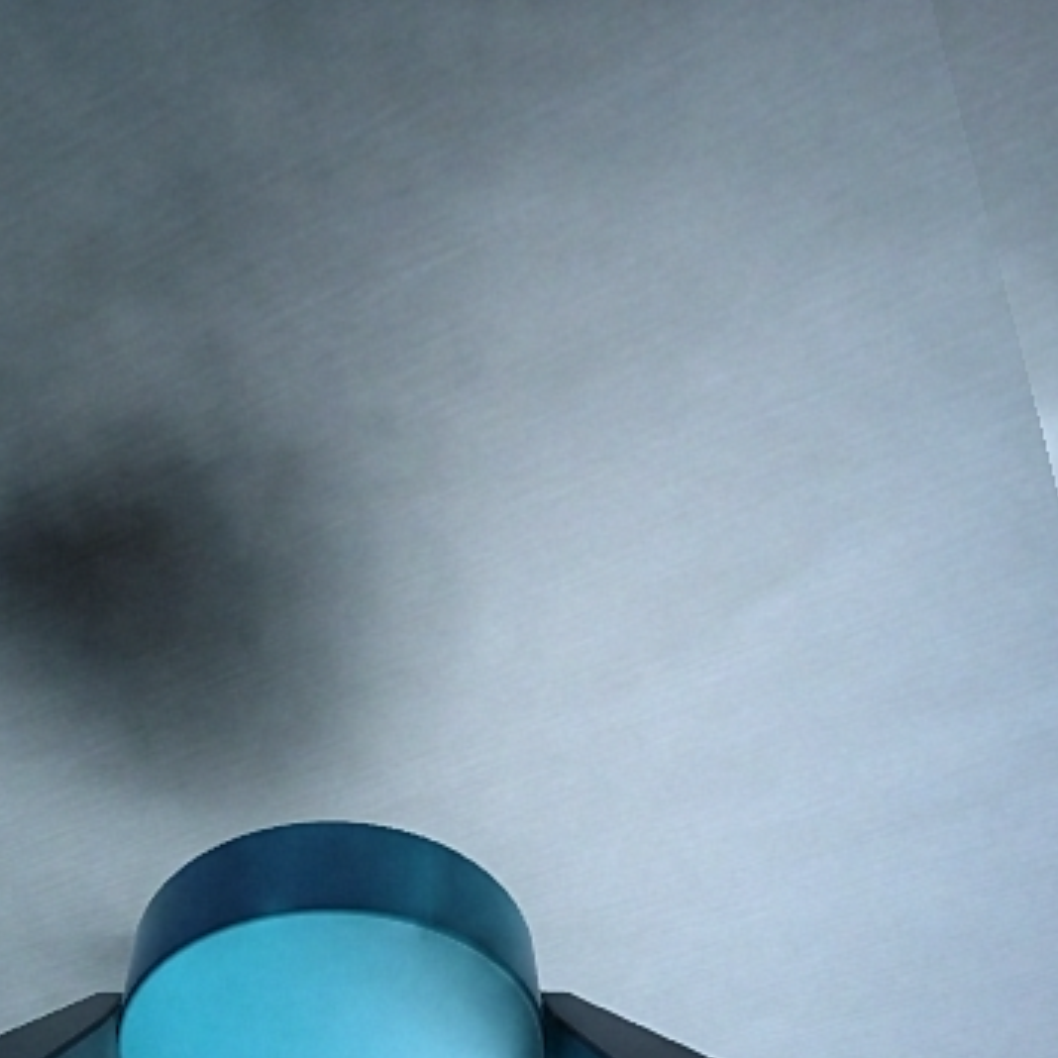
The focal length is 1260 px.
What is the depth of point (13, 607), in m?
0.172
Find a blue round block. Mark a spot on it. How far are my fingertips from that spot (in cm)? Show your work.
Where the fingertips would meet: pixel (347, 1018), depth ≈ 15.9 cm
Blue round block: pixel (280, 1044), depth ≈ 14.8 cm
Forward = object depth − fingertip depth = 14.8 − 15.9 = -1.1 cm
Right of the fingertips ≈ -0.8 cm
Down from the fingertips ≈ 0.0 cm
Distance = √(forward² + right² + down²) = √((-1.1)² + (-0.8)² + 0.0²) = 1.4 cm
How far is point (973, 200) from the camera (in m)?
0.141
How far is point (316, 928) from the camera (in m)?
0.138
